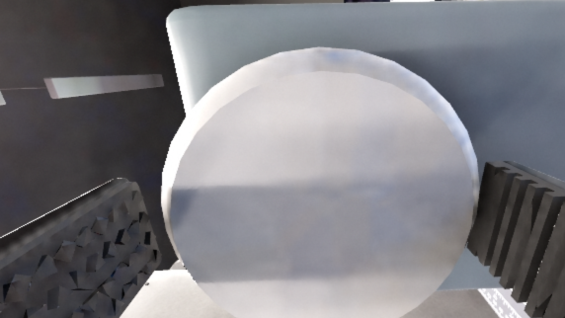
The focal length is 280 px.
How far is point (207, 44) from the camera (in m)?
0.08
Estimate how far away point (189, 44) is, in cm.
8.2
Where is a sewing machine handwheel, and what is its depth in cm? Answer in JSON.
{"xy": [343, 165], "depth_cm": 5.5}
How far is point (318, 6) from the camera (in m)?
0.08
